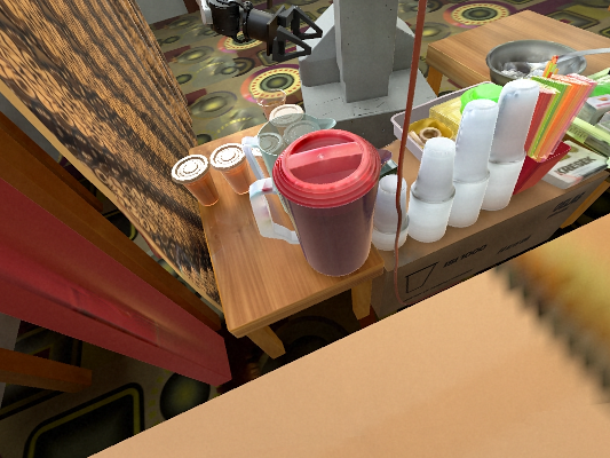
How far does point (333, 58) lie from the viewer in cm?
115.8

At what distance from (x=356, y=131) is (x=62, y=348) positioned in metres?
1.287

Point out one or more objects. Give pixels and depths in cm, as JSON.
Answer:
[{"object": "cable", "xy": [399, 167], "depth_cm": 38.5}, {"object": "tea cup", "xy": [240, 176], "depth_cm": 74.0}, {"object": "red-lidded pitcher", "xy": [347, 230], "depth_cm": 46.4}]

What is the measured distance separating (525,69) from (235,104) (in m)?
1.417

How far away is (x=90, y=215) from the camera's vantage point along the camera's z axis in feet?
1.653

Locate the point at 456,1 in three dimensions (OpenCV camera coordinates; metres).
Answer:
(1.136, -1.699, 2.129)

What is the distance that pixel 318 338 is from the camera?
2.884 feet

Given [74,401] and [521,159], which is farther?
[74,401]

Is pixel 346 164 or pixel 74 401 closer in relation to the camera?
pixel 346 164

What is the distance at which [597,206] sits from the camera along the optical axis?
98.4 cm

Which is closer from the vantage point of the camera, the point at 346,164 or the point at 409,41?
the point at 346,164

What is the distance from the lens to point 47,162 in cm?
113.1

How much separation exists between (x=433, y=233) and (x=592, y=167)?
0.447m

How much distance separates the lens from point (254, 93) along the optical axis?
5.859 feet

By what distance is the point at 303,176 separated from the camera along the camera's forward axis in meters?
0.448

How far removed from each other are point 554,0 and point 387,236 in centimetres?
252.0

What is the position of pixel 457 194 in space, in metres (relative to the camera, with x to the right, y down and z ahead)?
(0.338, -0.077, 0.629)

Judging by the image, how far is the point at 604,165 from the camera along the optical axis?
2.269 ft
